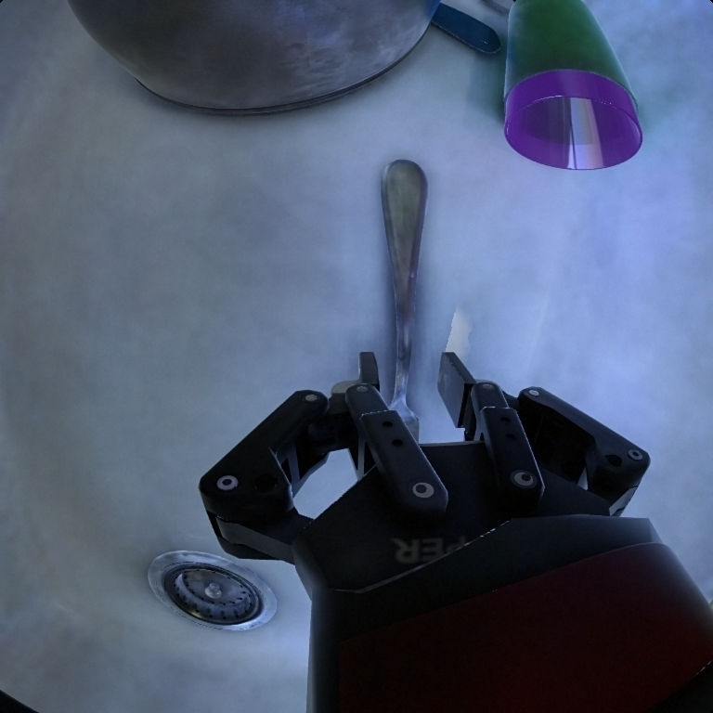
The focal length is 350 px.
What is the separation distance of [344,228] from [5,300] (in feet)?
0.76

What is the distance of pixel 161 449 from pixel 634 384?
10.77 inches

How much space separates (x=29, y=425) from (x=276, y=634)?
0.28 meters

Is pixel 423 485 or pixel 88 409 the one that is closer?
pixel 423 485

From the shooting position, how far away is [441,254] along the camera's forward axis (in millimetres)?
177

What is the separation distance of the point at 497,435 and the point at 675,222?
0.16 metres

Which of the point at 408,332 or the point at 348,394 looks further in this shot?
the point at 408,332

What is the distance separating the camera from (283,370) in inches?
7.19

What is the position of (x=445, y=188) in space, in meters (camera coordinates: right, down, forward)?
(0.048, -0.091, 0.168)

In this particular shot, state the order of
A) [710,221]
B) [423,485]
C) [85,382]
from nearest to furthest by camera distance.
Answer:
[423,485]
[710,221]
[85,382]

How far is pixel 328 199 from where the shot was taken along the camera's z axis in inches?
6.40

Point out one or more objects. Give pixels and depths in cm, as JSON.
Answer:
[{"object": "fork", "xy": [413, 192], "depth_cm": 16.4}, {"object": "blue knife", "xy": [480, 39], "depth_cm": 13.5}, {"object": "purple inner cup", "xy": [552, 103], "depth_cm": 15.3}]

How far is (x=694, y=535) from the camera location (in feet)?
0.28

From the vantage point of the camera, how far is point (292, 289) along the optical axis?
0.17 m

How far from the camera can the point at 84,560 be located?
20.0 cm

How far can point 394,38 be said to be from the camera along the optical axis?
0.10 m

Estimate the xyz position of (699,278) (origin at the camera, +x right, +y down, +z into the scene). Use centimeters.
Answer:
(16.6, -3.8, 10.5)

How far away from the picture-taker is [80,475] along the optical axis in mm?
181
